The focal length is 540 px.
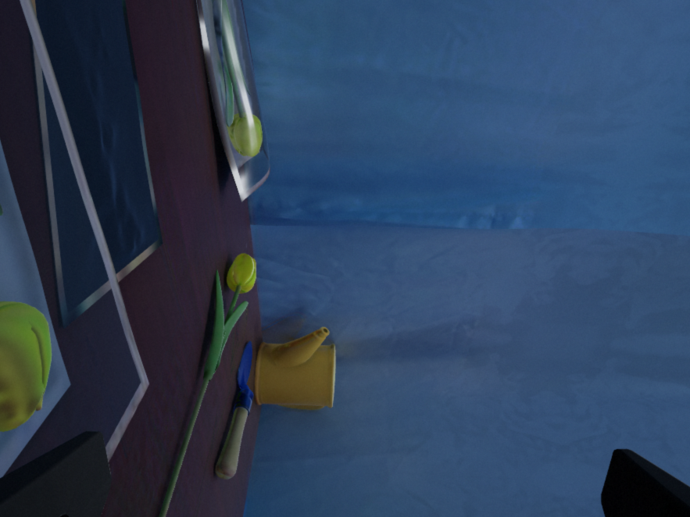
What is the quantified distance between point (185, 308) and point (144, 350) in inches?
3.53

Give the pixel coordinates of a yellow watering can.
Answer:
(294, 365)

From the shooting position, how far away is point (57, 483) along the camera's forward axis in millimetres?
91

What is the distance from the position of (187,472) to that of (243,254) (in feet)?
0.750

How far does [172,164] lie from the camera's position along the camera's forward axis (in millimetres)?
396

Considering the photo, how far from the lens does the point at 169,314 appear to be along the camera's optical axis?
40.7 centimetres

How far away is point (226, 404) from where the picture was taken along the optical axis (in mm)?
619

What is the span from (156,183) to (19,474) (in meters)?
0.302

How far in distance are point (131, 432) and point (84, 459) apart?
26.8cm

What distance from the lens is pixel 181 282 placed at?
43.2 cm

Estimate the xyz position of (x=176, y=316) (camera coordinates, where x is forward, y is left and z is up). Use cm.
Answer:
(42.4, 13.1, -4.5)

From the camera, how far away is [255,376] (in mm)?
810

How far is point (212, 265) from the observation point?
1.736 feet

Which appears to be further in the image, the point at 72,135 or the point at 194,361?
the point at 194,361

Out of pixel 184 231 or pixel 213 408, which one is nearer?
pixel 184 231

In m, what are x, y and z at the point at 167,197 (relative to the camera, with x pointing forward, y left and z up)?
(0.389, 0.128, 0.044)

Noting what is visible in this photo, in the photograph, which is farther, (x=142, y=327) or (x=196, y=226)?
(x=196, y=226)

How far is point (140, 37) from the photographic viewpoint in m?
0.326

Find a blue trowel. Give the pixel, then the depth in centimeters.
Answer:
(230, 462), 57.3 centimeters
